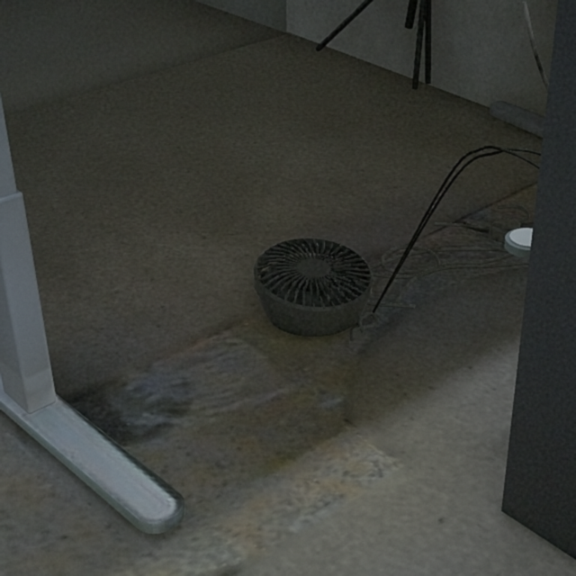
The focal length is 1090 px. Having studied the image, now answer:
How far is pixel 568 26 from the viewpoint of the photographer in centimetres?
111.7

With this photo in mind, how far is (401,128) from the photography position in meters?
2.60

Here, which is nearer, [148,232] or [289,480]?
[289,480]

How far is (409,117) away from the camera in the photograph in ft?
8.72

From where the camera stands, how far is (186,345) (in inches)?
72.46

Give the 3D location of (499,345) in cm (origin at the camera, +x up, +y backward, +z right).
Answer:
(-9.6, -182.2, 35.3)

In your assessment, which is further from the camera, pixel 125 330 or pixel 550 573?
pixel 125 330

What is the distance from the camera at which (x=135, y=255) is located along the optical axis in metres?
2.11

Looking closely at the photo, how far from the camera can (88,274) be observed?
2046mm

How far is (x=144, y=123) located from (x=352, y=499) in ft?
4.63

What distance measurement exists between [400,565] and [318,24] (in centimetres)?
201.7

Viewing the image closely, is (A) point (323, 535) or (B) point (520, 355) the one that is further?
(A) point (323, 535)

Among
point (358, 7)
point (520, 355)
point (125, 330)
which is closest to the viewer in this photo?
point (520, 355)

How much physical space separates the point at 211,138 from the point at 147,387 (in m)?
0.98

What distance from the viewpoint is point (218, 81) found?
9.488 feet

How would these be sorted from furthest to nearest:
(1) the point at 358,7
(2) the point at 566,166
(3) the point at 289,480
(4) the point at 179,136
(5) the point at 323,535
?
(1) the point at 358,7
(4) the point at 179,136
(3) the point at 289,480
(5) the point at 323,535
(2) the point at 566,166

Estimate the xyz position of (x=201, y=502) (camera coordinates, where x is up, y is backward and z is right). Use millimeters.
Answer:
(-298, -1511, -121)

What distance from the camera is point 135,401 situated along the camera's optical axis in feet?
5.61

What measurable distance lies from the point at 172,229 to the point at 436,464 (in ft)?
2.79

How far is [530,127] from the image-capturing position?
2529 millimetres

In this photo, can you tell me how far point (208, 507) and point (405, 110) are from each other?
1.46 m

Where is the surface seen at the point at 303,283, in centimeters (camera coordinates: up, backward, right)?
(0.7, -187.0, 2.7)

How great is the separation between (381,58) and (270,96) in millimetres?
352
